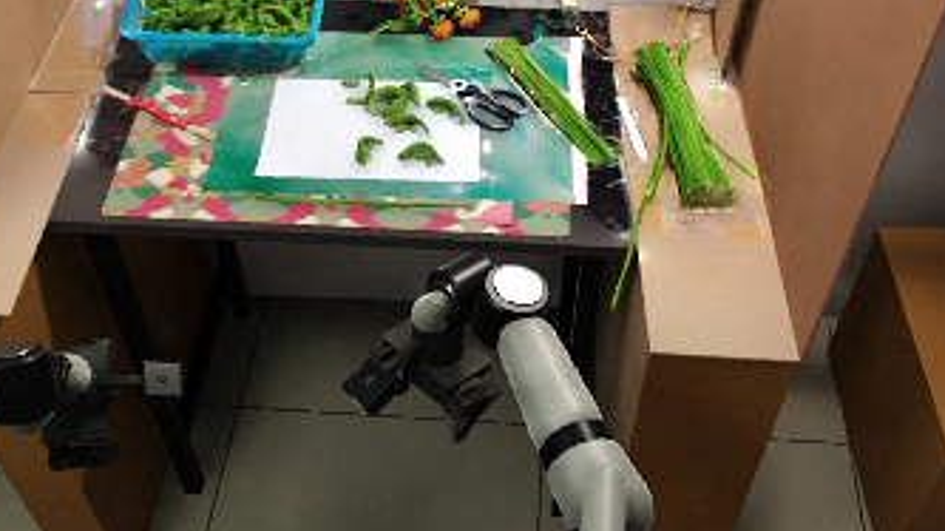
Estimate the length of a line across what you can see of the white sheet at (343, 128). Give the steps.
True size ≈ 29.9 cm
Edge pixels: (267, 127), (479, 132)
Apparent size = √((479 − 267)² + (132 − 127)²) = 212 px
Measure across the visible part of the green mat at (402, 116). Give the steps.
True size ≈ 46.6 cm
Edge pixels: (224, 110), (549, 121)
Apparent size = √((549 − 224)² + (121 − 110)²) = 325 px
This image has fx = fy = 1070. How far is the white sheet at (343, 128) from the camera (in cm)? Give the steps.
Distance = focal length × true size / apparent size = 1070 × 29.9 / 212 = 150.9 cm
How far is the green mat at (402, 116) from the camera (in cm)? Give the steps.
Distance = focal length × true size / apparent size = 1070 × 46.6 / 325 = 153.4 cm
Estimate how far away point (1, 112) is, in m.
1.465
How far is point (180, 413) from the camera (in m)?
1.896
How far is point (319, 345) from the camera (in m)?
2.218
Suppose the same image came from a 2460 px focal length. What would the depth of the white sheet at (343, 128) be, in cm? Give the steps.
Distance = focal length × true size / apparent size = 2460 × 29.9 / 212 = 347.0 cm
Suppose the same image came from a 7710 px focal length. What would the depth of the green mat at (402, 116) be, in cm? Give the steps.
Distance = focal length × true size / apparent size = 7710 × 46.6 / 325 = 1105.5 cm
